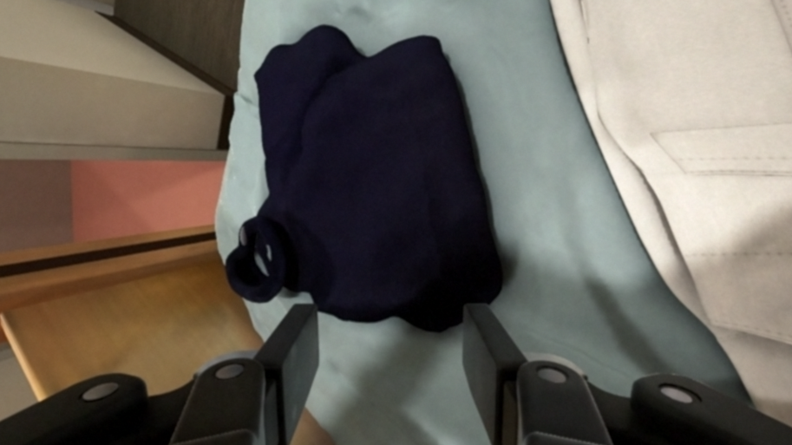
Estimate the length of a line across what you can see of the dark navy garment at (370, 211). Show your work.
Physical span: about 18.6 cm
Edges: (357, 322), (392, 43)
Span in pixels = sqrt((392 - 357)^2 + (322 - 43)^2) = 281 px
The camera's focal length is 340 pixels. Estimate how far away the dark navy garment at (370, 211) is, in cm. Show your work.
Depth = focal length * physical span / span in pixels = 340 * 18.6 / 281 = 22.5 cm
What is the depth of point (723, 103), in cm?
14.5
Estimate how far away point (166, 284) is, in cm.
41.2
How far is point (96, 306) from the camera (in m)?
0.35
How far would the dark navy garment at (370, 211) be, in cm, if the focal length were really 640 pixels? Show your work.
Depth = focal length * physical span / span in pixels = 640 * 18.6 / 281 = 42.4 cm
